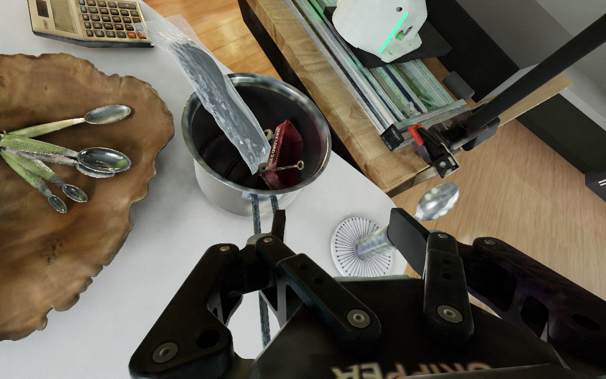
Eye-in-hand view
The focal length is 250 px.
In this wrist-cam shot, is the teaspoon on the left or the right side of the fingers?
right

lateral/vertical alignment correction for the dark red container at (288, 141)
Use inches. Number only. Positive means right and down.
-1.3, -0.9

From the wrist camera, does the silver cylinder show up left or right of the gripper?
right

Is the clear plastic strip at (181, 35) located at the right of the gripper, in this picture? Reply YES or NO.
NO

Teleop check — nudging the hand 20 inches forward, would it still be short of the clear plastic strip? Reply YES or NO.
NO

